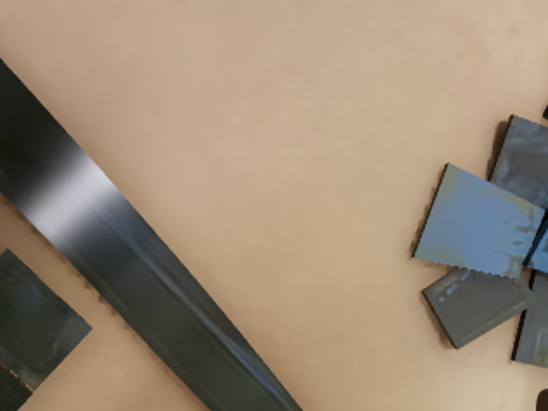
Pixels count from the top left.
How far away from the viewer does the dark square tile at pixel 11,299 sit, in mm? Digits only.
173

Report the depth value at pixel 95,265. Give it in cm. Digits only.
17.9

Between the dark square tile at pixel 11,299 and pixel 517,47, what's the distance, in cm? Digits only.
15.4

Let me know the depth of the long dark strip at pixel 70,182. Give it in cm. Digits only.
17.7

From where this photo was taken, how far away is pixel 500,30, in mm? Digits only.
214

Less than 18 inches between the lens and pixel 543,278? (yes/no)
yes

